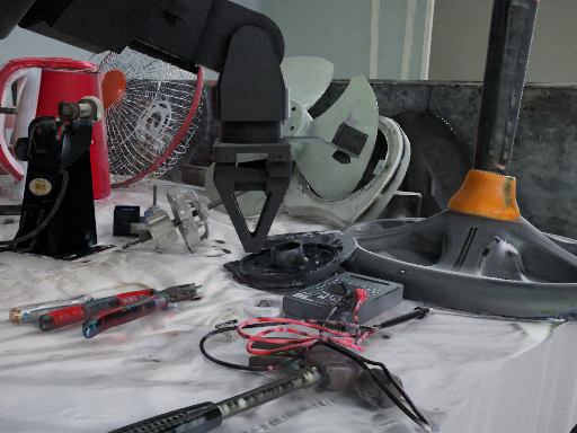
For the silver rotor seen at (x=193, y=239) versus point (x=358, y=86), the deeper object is point (x=358, y=86).
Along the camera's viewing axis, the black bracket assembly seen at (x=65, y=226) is 754 mm out.
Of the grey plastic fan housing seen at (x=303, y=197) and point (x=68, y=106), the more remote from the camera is the grey plastic fan housing seen at (x=303, y=197).
